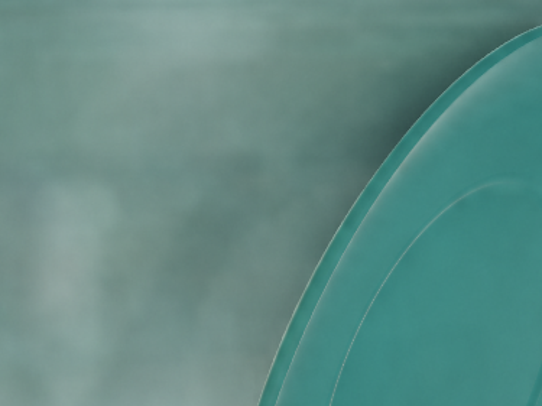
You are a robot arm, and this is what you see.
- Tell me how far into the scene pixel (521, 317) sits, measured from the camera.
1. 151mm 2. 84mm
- 1. 151mm
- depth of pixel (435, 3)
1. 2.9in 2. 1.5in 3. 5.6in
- 3. 5.6in
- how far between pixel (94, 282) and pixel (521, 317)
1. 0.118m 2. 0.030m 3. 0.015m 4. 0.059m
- 4. 0.059m
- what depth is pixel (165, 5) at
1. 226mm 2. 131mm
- 2. 131mm
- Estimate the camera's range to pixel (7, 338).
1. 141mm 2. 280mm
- 1. 141mm
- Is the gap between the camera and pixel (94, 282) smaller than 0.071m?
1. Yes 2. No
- 2. No
